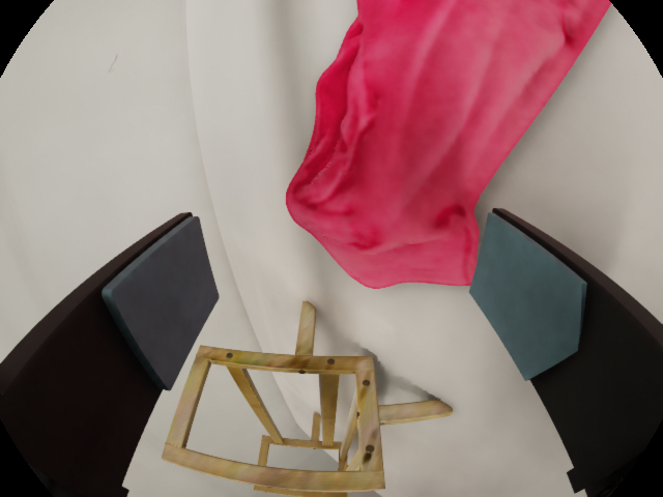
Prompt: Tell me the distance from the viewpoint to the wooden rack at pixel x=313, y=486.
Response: 14.2 cm

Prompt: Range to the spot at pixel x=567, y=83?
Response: 6.4 cm

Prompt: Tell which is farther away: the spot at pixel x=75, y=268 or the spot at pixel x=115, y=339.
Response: the spot at pixel x=75, y=268

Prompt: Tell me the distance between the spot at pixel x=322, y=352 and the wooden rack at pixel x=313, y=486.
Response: 22.0 cm

